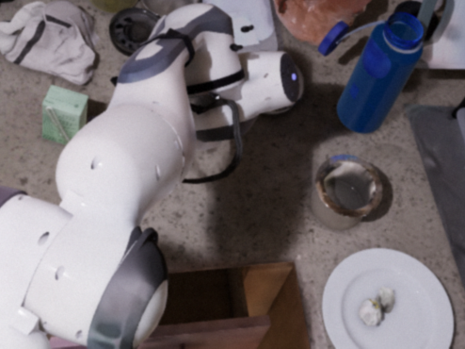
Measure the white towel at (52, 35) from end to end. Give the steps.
Real size ~ 15.8 cm
Endpoints: (5, 19), (92, 49)
Apparent size = sqrt((92 - 5)**2 + (49 - 19)**2) = 92 px
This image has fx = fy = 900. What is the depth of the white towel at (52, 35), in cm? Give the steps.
Depth = focal length * real size / apparent size = 900 * 15.8 / 92 = 154.6 cm
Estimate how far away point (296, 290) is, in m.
1.601
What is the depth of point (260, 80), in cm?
119.5
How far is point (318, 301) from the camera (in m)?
1.464
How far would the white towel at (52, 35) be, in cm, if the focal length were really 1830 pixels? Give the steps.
Depth = focal length * real size / apparent size = 1830 * 15.8 / 92 = 314.3 cm
